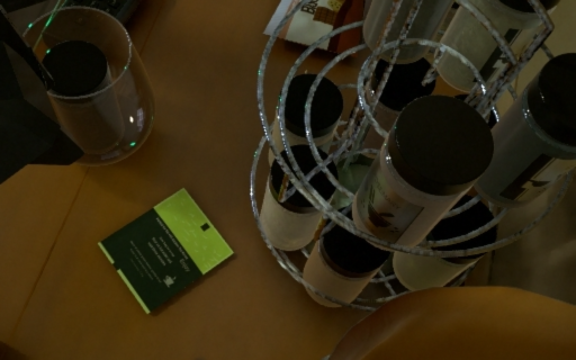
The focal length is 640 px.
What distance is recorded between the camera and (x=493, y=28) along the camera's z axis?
25.6 cm

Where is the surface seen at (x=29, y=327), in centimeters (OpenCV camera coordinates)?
(-17.8, 10.2, 43.7)

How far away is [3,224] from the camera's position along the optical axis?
464 mm

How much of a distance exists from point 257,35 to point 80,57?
0.18 m

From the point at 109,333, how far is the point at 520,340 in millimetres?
299

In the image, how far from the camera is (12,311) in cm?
44.0

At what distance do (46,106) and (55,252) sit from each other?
10.33 inches

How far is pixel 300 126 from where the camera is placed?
40.5cm

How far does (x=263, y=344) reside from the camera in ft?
1.48

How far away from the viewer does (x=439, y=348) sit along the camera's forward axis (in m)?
0.25

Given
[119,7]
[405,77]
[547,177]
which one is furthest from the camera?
[119,7]

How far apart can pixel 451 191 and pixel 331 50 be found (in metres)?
0.30

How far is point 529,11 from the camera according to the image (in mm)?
312

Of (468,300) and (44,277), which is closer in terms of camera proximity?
(468,300)

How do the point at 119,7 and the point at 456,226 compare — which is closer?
the point at 456,226

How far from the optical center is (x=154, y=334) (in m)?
0.44

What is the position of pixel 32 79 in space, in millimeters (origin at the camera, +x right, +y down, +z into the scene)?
(-92, -36, 229)
